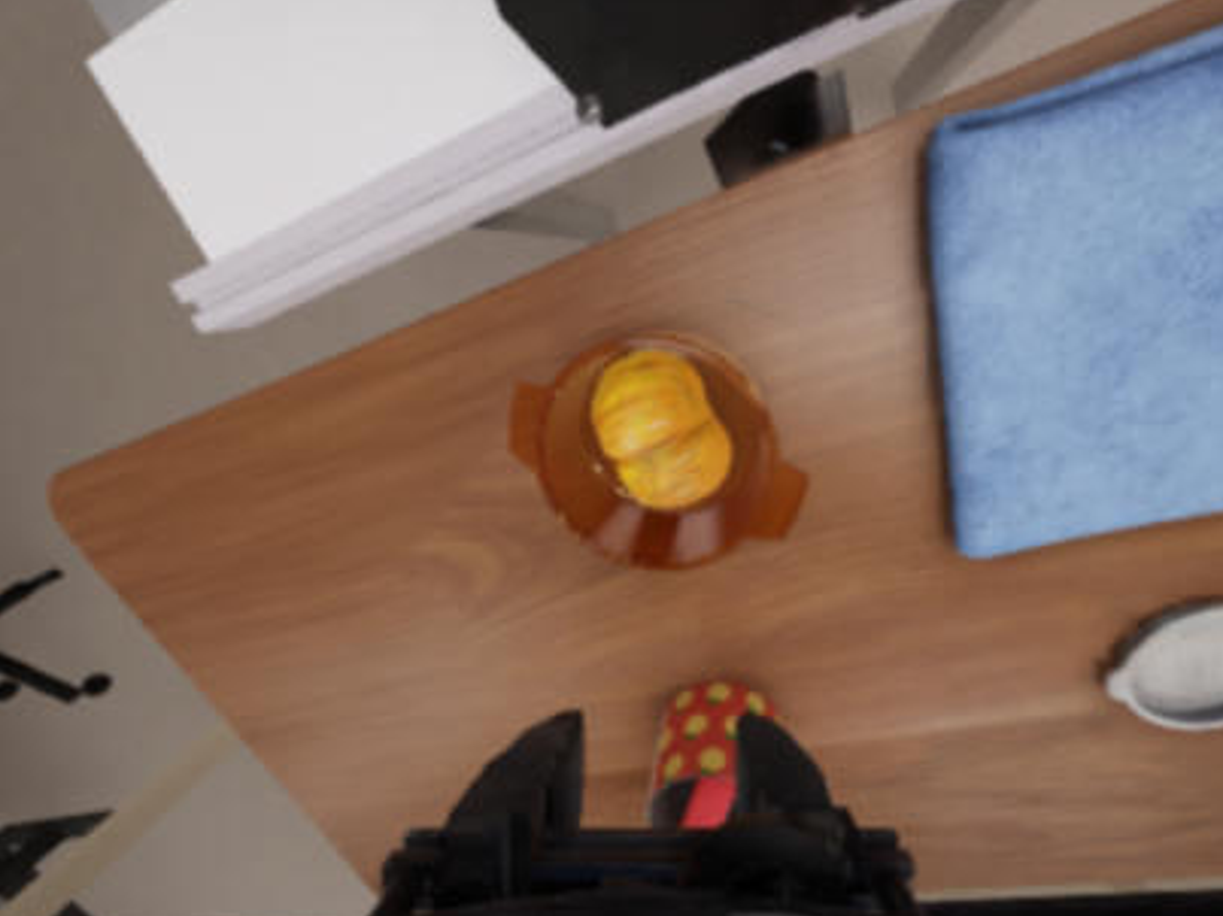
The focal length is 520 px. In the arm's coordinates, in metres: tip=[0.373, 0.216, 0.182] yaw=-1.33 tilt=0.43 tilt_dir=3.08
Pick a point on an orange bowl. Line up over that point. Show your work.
Orange bowl: pixel (738, 508)
Where the gripper would land: (696, 559)
Offset right in the image ≈ 0.019 m
Offset up in the image ≈ 0.038 m
Image right, in the arm's axes = (cos(yaw), sin(yaw)) = (cos(-1.33), sin(-1.33)) = (0.238, -0.971)
Image up, in the arm's axes = (-sin(yaw), cos(yaw)) = (0.971, 0.238)
Move = offset right × image right + offset up × image up = 0.019 × (0.238, -0.971) + 0.038 × (0.971, 0.238) = (0.041, -0.009) m
Goal = tip + move = (0.373, 0.216) + (0.041, -0.009) = (0.414, 0.207) m
Distance to move = √(0.041² + (-0.009)²) = 0.042 m
Lined up already (within 0.02 m)? 0.042 ≥ 0.02, so no
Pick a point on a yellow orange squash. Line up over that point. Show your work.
Yellow orange squash: pixel (666, 441)
Where the gripper would land: (696, 559)
Offset right in the image ≈ -0.009 m
Offset up in the image ≈ 0.066 m
Image right, in the arm's axes = (cos(yaw), sin(yaw)) = (cos(-1.33), sin(-1.33)) = (0.238, -0.971)
Image up, in the arm's axes = (-sin(yaw), cos(yaw)) = (0.971, 0.238)
Move = offset right × image right + offset up × image up = -0.009 × (0.238, -0.971) + 0.066 × (0.971, 0.238) = (0.062, 0.024) m
Goal = tip + move = (0.373, 0.216) + (0.062, 0.024) = (0.435, 0.240) m
Distance to move = √(0.062² + 0.024²) = 0.066 m
Lined up already (within 0.02 m)? 0.066 ≥ 0.02, so no
